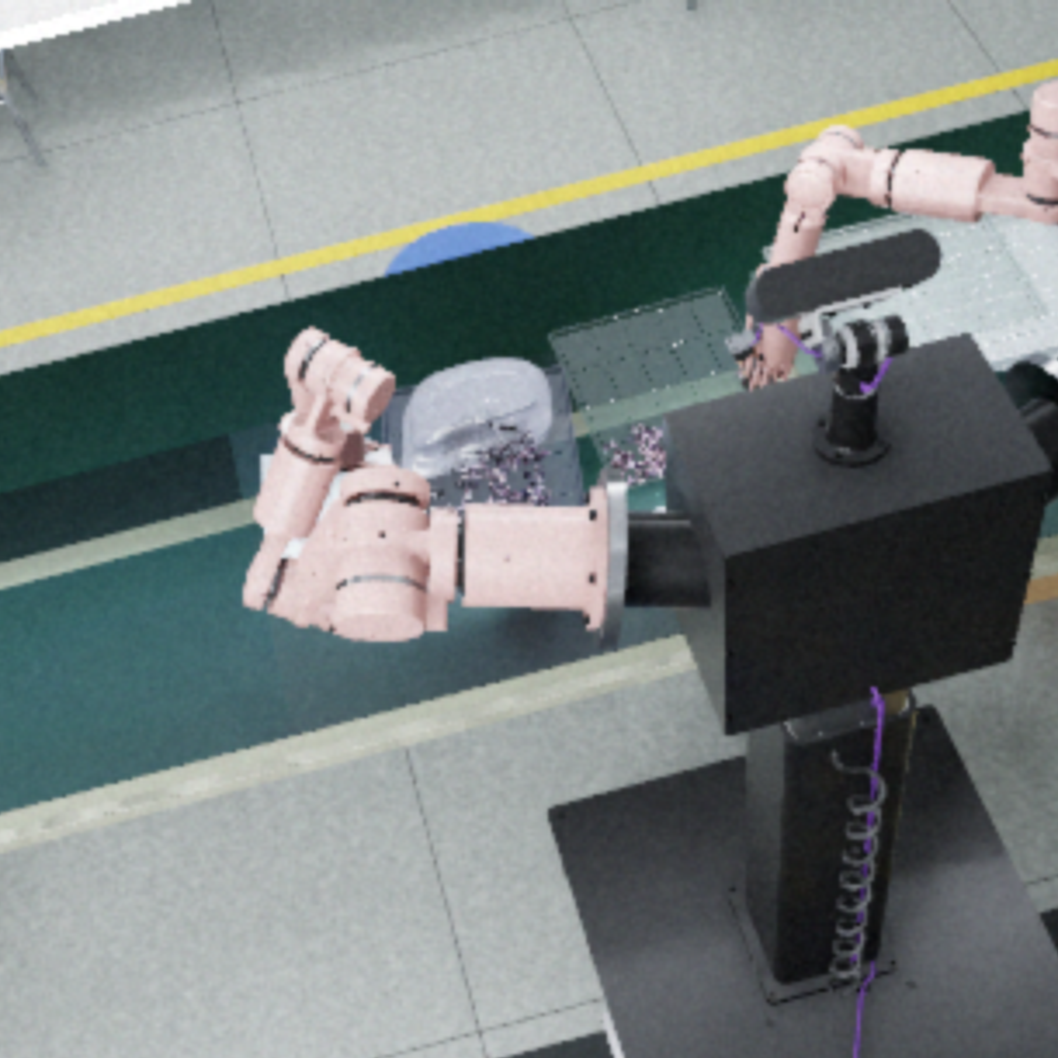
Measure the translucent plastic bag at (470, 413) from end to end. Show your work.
Real size ≈ 20.1 cm
Endpoints: (402, 435), (551, 389)
Size in the image = √((551 − 402)² + (435 − 389)²) = 156 px
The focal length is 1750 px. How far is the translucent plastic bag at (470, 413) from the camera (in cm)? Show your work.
Depth = focal length × real size ÷ size in the image = 1750 × 20.1 ÷ 156 = 225.5 cm
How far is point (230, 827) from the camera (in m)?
2.887
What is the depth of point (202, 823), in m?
2.899
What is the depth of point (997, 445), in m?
1.503
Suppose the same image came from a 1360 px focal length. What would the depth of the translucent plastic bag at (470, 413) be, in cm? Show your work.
Depth = focal length × real size ÷ size in the image = 1360 × 20.1 ÷ 156 = 175.2 cm
